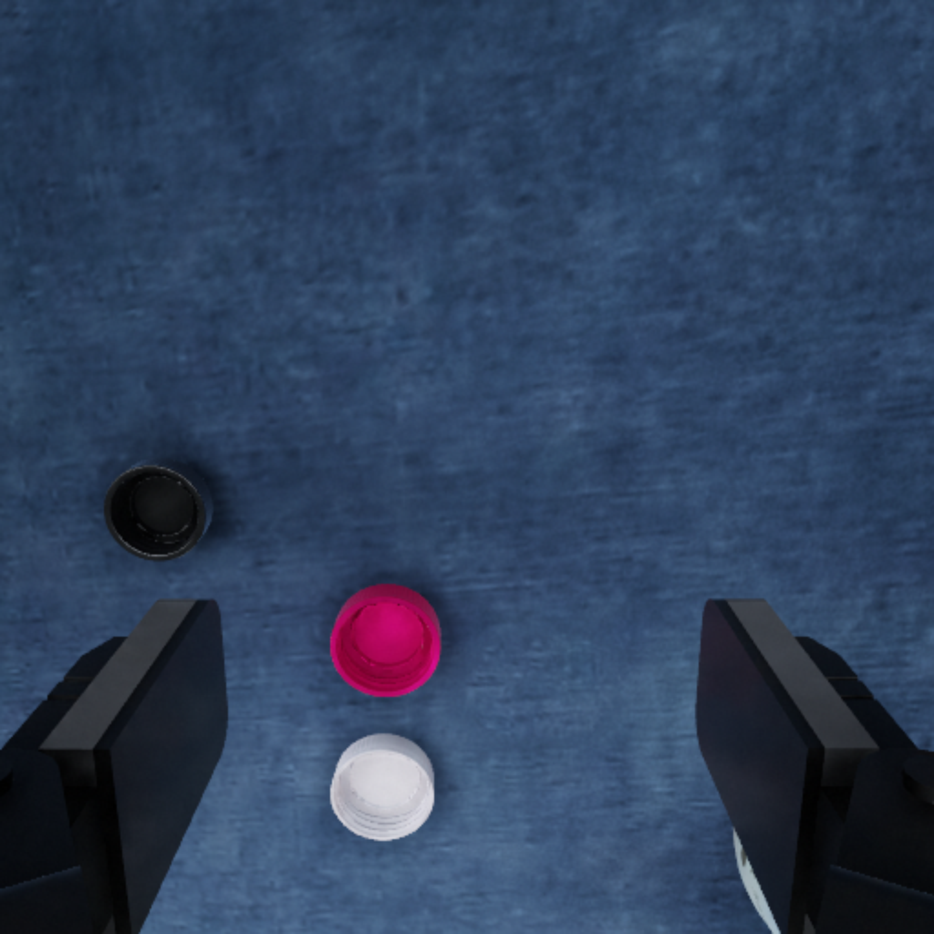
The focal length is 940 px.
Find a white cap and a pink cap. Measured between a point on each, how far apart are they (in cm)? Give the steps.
White cap: at (383, 787), depth ≈ 30.5 cm
Pink cap: at (363, 653), depth ≈ 29.2 cm
Offset in the image plane ≈ 4.6 cm
Depth offset = 30.5 - 29.2 = 1.3 cm
Distance = sqrt(offset in the image plane^2 + depth offset^2) = sqrt(4.6^2 + 1.3^2) = 4.8 cm
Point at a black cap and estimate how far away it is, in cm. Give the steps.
Pixel: (150, 517)
Edge pixels: (121, 547), (195, 472)
Apparent size = sqrt((195 - 121)^2 + (547 - 472)^2) = 105 px
Actual size ≈ 3.1 cm
Distance from the camera = focal length * actual size / apparent size = 940 * 3.1 / 105 = 27.8 cm
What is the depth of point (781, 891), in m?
0.093
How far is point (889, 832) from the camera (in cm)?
7.3
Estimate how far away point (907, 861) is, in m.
0.070
